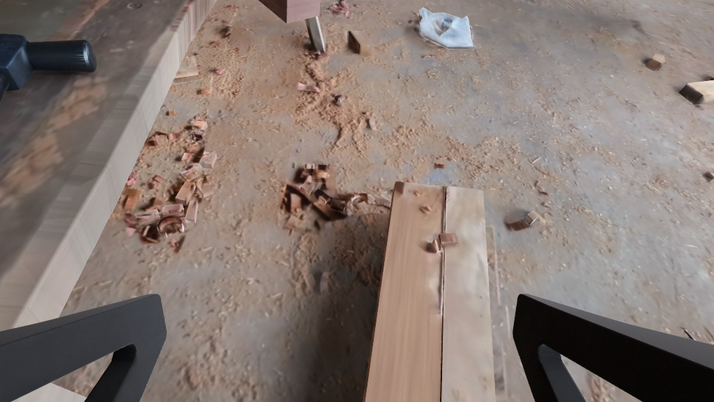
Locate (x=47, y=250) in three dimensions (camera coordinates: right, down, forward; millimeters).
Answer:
(-181, 29, 229)

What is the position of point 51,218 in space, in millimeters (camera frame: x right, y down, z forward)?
(-190, 11, 242)

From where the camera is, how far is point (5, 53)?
29.1 cm

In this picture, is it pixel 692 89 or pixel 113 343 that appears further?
pixel 692 89

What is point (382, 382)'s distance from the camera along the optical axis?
512 millimetres

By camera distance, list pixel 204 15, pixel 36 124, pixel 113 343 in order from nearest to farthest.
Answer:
1. pixel 113 343
2. pixel 36 124
3. pixel 204 15

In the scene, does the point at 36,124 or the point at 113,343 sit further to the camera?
the point at 36,124

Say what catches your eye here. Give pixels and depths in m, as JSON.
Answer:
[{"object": "pale offcut", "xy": [692, 91], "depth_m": 1.339}, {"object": "light brown board", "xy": [409, 315], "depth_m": 0.576}, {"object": "white plastic bag", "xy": [443, 31], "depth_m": 1.358}, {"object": "pale board", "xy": [470, 288], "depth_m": 0.619}]

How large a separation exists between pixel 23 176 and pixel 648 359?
0.334 metres

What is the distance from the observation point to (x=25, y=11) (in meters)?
0.371

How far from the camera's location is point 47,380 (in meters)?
0.070

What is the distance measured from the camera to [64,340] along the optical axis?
0.074 metres

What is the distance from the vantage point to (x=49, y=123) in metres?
0.289

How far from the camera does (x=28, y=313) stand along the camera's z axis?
0.209m

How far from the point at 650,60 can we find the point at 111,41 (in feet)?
5.711

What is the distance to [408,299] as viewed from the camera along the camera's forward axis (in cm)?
59.2

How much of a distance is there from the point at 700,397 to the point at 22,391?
104 millimetres

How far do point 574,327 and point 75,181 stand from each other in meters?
0.298
